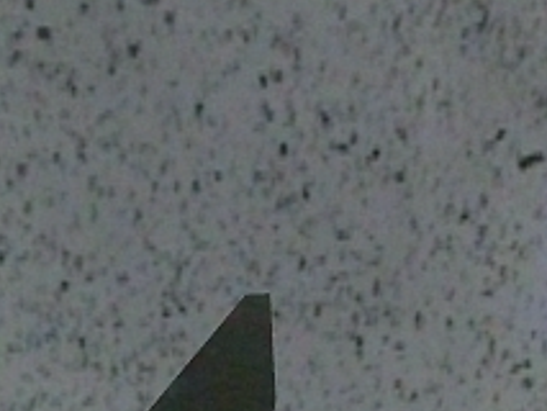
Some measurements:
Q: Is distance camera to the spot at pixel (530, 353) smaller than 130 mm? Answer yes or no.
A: no
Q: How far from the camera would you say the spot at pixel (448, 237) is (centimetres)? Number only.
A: 26
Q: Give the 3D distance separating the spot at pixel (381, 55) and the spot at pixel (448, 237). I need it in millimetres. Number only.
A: 35
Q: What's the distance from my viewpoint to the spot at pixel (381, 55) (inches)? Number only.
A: 10
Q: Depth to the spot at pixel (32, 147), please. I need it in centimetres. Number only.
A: 25
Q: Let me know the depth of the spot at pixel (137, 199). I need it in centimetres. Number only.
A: 25
